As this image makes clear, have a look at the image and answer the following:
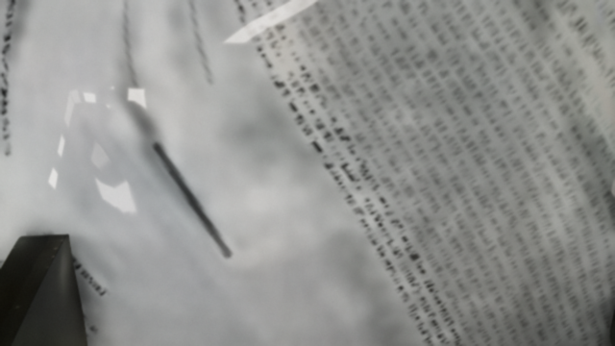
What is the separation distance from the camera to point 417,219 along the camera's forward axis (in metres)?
0.108

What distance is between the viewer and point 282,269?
115 millimetres

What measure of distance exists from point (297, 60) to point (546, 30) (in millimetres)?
34

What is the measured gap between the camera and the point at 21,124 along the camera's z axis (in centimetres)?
10.5

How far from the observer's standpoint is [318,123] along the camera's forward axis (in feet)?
0.338

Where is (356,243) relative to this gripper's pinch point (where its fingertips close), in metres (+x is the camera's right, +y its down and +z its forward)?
(0.001, -0.001, -0.012)

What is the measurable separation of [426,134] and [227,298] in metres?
0.043

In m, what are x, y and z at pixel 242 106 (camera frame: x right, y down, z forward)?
(-0.009, -0.010, 0.103)

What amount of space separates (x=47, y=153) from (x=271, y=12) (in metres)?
0.039

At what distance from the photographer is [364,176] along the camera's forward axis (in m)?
0.106

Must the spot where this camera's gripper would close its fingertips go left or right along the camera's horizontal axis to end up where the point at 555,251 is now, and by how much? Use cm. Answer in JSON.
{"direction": "right", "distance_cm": 3.2}

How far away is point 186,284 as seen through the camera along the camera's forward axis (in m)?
0.116

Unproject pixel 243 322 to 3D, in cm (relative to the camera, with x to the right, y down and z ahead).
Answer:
(-1.1, 2.5, 11.9)

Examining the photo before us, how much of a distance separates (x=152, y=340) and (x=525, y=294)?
0.202 feet

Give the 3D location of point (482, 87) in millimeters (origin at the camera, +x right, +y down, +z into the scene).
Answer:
(24, -12, 98)

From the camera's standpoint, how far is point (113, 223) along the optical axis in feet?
0.357

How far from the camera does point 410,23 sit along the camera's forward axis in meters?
0.095

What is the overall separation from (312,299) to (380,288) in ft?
0.037

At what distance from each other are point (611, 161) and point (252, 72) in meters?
0.053

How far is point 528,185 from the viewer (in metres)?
0.104

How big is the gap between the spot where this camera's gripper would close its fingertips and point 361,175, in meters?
0.022
